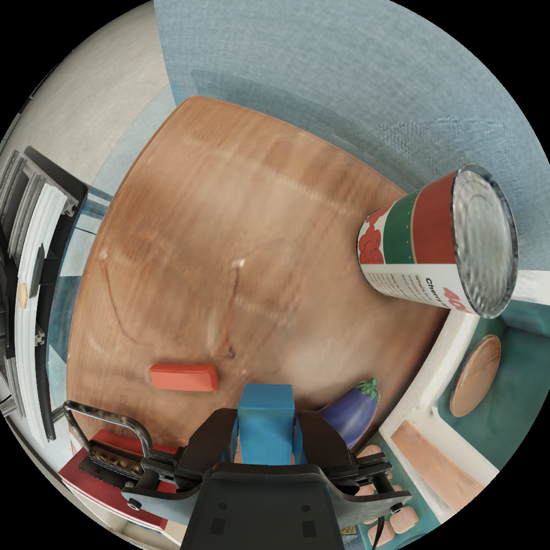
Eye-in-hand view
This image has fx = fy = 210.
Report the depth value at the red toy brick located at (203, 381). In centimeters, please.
Close to 11.5 centimetres.
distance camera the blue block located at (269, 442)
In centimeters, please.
8.4 centimetres or so.
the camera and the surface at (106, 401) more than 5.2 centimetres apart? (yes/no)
yes
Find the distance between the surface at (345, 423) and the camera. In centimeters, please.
10.2 centimetres.
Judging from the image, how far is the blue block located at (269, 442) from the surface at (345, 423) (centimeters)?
Close to 5.1 centimetres.
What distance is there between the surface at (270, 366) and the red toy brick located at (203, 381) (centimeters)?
Around 4.5 centimetres.
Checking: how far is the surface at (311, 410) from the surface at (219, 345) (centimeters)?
Best guess: 8.4 centimetres.
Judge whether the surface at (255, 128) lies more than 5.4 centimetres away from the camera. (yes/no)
yes
